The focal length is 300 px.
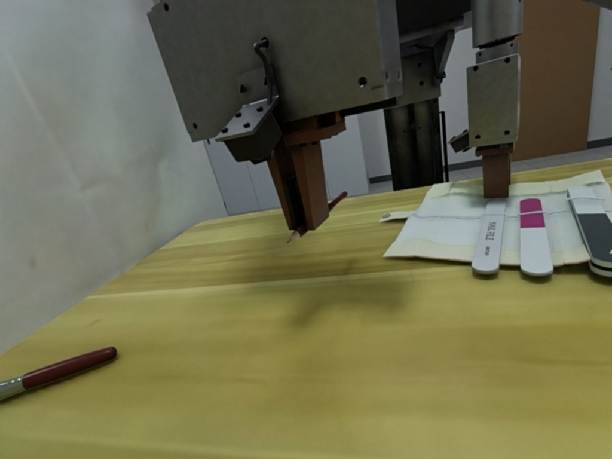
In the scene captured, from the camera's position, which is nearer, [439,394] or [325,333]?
[439,394]

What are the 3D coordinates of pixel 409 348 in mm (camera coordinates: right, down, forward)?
(67, 77, 192)

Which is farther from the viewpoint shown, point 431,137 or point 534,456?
point 431,137

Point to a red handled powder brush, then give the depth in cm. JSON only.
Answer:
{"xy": [96, 359], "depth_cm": 24.1}

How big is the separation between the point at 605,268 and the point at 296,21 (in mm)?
250

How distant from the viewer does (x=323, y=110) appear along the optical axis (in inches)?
6.37

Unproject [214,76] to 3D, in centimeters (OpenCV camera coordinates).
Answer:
(-5.7, -9.5, 18.5)

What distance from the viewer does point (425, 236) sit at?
0.326 meters

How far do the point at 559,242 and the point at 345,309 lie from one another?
0.641 ft

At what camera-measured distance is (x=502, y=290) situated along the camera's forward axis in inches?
8.84

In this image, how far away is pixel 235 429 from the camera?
166 millimetres

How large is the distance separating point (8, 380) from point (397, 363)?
29.1cm

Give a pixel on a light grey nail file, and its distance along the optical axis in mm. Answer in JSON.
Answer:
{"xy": [487, 261], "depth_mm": 248}

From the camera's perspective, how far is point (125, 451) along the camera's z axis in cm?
16.8

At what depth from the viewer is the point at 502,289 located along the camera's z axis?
22.6 cm

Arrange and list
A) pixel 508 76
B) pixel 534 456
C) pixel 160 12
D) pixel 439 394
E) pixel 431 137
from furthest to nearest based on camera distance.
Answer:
pixel 431 137
pixel 508 76
pixel 160 12
pixel 439 394
pixel 534 456

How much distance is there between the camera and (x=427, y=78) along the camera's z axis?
0.728 meters

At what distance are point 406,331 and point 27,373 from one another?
0.958ft

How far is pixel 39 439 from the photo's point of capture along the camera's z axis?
18.9cm
